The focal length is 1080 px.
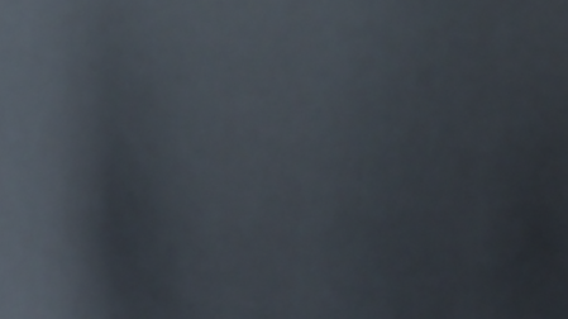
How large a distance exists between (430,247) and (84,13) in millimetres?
87

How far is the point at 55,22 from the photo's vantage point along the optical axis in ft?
0.662

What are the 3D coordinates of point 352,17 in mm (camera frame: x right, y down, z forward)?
(13, -27, 207)

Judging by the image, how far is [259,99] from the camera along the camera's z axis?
0.213 meters

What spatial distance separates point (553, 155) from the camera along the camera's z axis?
224mm

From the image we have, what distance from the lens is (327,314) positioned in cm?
23.6

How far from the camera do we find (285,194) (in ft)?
0.729

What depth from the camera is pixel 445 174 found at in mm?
223

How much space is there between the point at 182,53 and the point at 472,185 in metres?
0.065

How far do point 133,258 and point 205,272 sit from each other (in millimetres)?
16

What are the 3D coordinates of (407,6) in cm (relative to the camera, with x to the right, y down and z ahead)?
(2.3, -2.9, 20.7)

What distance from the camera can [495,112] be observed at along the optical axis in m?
0.218

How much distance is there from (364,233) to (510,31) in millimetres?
50

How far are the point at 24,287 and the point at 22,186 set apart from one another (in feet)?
0.080

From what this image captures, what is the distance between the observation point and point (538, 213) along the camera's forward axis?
22.9cm

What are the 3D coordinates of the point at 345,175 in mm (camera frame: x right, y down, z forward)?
(12, 3, 222)

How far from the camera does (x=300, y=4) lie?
8.07 inches
